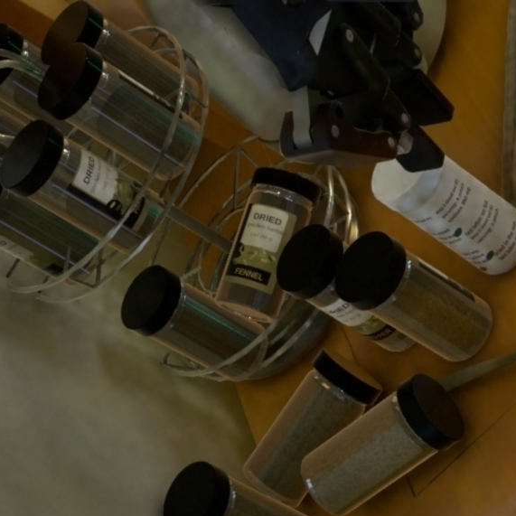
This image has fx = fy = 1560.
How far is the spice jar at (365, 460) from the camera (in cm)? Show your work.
Physical size ≈ 3.9 cm
Opposite edges: (343, 429), (385, 487)
Apparent size = √((385 - 343)² + (487 - 429)²) = 72 px
Depth = focal length × physical size / apparent size = 1560 × 3.9 / 72 = 84.5 cm
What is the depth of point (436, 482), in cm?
84.9
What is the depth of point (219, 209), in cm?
113.3
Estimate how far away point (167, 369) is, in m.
0.99
